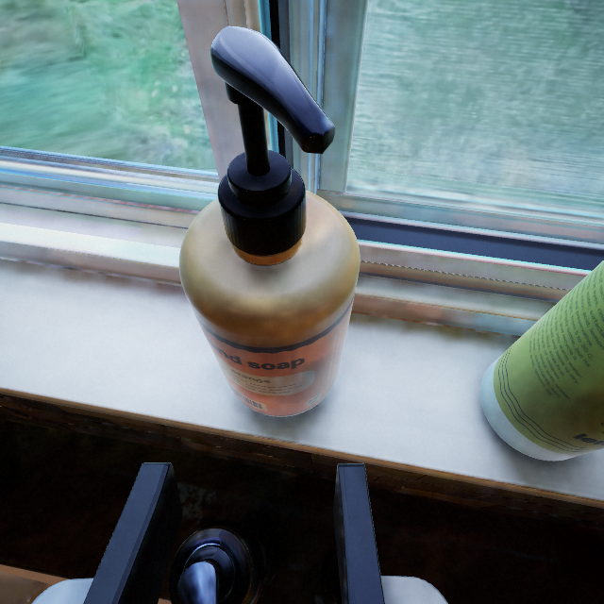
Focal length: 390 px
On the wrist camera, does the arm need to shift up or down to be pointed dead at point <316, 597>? down
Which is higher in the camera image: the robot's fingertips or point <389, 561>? the robot's fingertips
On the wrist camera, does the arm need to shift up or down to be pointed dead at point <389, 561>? down
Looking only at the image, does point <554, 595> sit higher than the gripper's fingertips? no
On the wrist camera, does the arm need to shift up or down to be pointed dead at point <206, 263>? up
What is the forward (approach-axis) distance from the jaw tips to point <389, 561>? 170 millimeters
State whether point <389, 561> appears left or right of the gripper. right
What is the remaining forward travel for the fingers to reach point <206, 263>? 50 millimeters
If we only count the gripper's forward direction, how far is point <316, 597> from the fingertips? 143 millimeters
